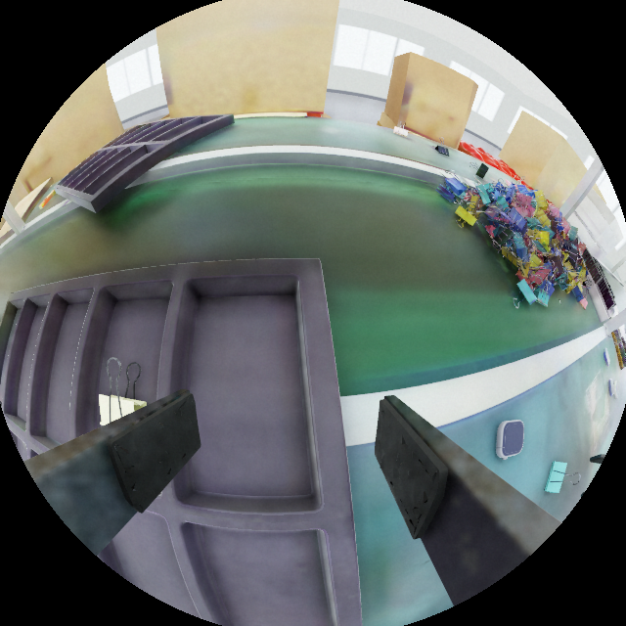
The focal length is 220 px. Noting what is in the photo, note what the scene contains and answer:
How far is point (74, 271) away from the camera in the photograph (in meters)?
0.21

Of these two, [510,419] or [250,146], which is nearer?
[510,419]

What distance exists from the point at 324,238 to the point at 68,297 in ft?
1.10

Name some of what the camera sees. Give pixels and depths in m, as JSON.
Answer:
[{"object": "dark compartment tray", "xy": [142, 147], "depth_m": 0.319}]

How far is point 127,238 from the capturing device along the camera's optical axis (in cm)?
24.8

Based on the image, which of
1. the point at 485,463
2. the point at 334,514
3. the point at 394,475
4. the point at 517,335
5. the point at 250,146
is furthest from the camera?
the point at 250,146

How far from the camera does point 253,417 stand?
14.6cm

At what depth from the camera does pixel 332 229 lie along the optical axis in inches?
10.84

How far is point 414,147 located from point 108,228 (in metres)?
0.72

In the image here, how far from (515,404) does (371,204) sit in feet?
1.10

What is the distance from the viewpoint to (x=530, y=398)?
0.17 meters

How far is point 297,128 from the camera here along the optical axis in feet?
1.34

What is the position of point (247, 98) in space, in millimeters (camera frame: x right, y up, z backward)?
(-197, 650, -437)

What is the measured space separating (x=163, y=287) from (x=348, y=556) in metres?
0.25

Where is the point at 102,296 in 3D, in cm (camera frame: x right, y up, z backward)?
(-20.9, 1.6, -15.3)

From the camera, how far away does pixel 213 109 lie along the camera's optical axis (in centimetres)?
45.5

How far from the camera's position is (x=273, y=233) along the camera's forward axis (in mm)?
263

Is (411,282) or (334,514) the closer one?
(334,514)
